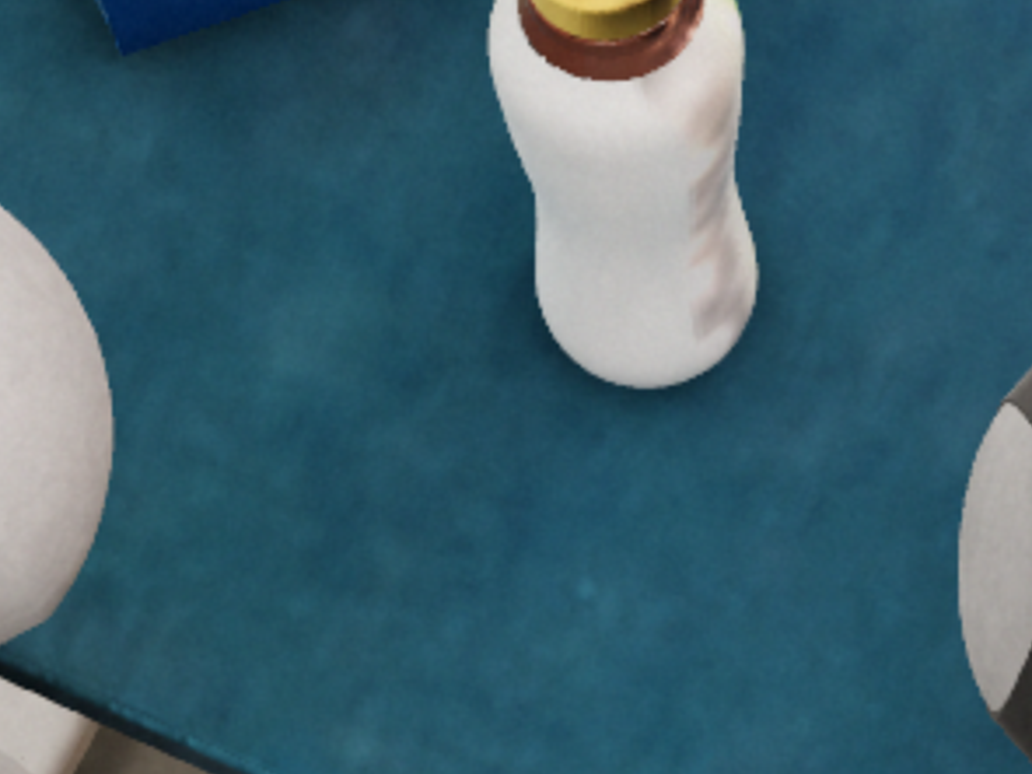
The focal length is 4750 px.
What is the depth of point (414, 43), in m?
1.378
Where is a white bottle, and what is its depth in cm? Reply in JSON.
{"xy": [627, 183], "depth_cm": 121.0}
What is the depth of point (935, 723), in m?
1.296
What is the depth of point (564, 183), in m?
1.218
